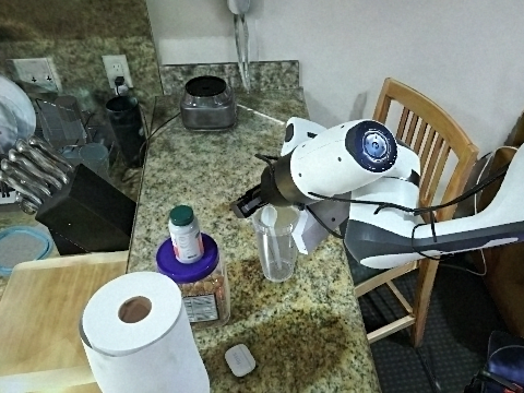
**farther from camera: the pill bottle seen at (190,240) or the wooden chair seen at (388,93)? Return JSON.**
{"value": "wooden chair"}

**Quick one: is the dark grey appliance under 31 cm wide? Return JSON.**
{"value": true}

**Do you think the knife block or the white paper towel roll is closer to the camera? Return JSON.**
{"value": "white paper towel roll"}

